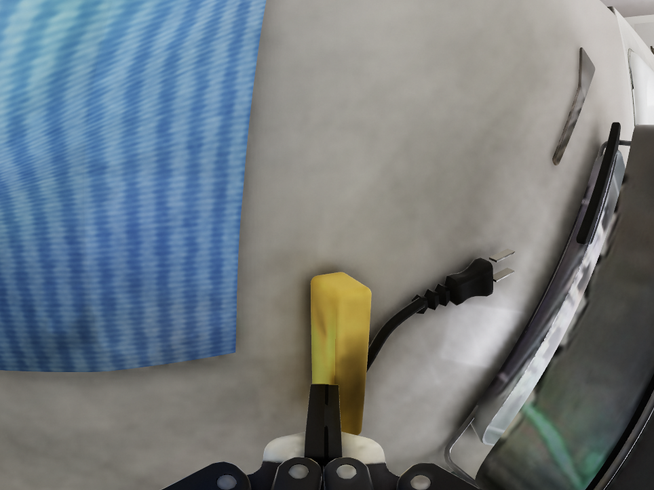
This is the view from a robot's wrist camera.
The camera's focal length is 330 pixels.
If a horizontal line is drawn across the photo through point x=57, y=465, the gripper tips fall above it.
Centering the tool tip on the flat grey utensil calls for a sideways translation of 8.5 inches right.
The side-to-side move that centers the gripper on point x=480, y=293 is 3.2 inches right.
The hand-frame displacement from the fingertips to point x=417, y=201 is 1.6 inches right, 2.8 inches up and 1.7 inches forward.
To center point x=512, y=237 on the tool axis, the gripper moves 4.5 inches right and 1.9 inches up.
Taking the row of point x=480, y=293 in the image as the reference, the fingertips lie below it.
